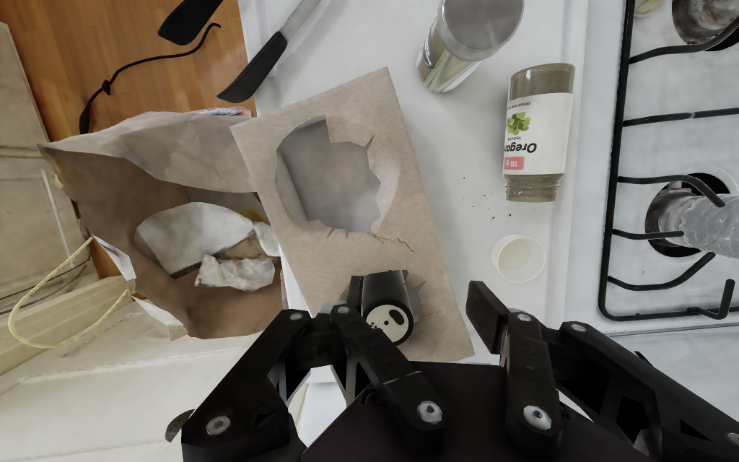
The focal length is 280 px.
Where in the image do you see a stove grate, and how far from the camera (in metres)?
[623, 76], 0.282 metres

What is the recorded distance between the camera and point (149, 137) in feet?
1.233

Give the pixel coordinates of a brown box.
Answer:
(374, 218)

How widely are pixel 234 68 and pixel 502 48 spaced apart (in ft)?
3.929

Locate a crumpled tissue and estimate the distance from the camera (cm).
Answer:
(257,276), 52.8 cm

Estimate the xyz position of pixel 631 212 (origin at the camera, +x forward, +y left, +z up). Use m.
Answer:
(0.339, -0.312, 0.022)

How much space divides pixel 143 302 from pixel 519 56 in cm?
51.1

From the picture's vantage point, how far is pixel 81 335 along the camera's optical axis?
313 millimetres

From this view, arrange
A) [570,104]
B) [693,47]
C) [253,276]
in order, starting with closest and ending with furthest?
[570,104] → [693,47] → [253,276]

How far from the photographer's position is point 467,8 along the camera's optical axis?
15.2 cm

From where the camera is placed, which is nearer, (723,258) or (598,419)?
(598,419)

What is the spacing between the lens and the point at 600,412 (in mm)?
102

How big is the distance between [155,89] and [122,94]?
0.138 metres

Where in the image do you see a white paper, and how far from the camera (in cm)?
(186,228), 45.3 cm

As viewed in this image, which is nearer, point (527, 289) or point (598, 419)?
point (598, 419)

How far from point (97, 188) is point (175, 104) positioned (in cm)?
100.2

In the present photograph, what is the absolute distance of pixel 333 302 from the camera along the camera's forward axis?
0.135m

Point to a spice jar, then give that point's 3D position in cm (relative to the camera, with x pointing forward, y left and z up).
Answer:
(538,157), at (21.9, -13.0, 5.6)

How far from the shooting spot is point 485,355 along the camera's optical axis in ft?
1.014

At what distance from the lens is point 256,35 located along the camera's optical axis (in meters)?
0.238

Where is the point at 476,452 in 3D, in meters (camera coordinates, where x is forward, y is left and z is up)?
(0.065, -0.025, -0.051)

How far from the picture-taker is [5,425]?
641 mm
